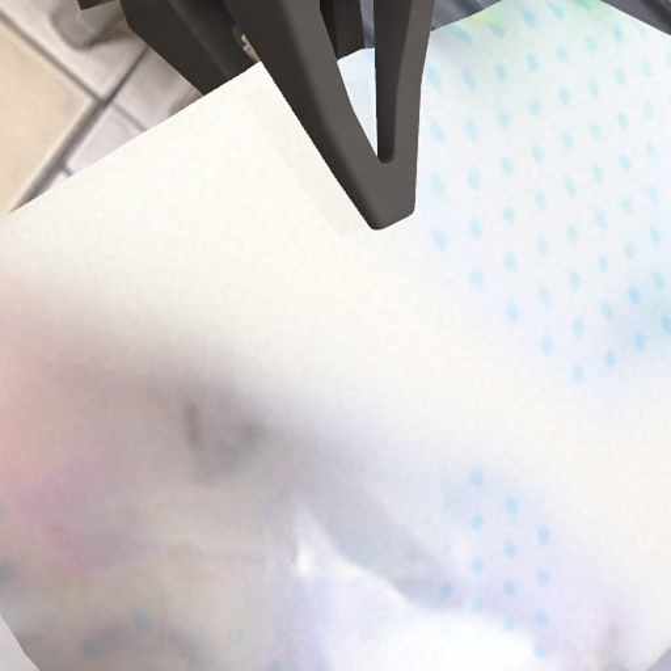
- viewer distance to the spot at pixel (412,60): 0.40 meters
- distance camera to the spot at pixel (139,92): 1.45 meters
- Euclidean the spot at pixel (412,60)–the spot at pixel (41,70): 1.04 meters
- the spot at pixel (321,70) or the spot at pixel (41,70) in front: the spot at pixel (321,70)
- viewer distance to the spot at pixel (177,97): 1.47 meters
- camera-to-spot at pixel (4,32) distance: 1.39 meters
